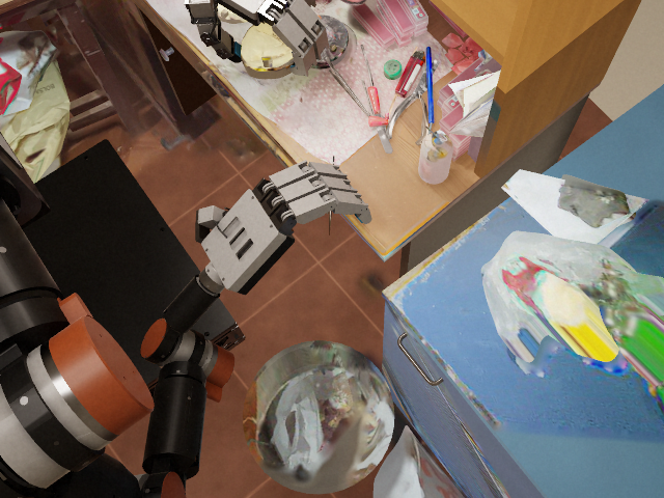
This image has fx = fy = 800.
- Is point x=541, y=164 less than 2 ft away from where the picture was taken? Answer yes or no.
- No.
- Depth to the folded cream papers near x=472, y=97, please. Use feet. Round it.
- 4 ft.
- Which is farther out, the plastic liquid bottle near x=442, y=157 or point x=18, y=357?
- The plastic liquid bottle near x=442, y=157.
- What depth would a depth sensor at the camera report for the pink tooth box near x=395, y=11? Use feet. Round it.
- 4 ft.
- What's the camera's distance to the silver pliers near x=421, y=84? Use feet. Round it.
- 4 ft.
- Does point x=251, y=280 or point x=0, y=288 sit farther from the camera?
- Point x=251, y=280.
- Report the point-to-point distance between point x=541, y=164 and point x=0, y=288. Use feet. Round it.
- 3 ft.
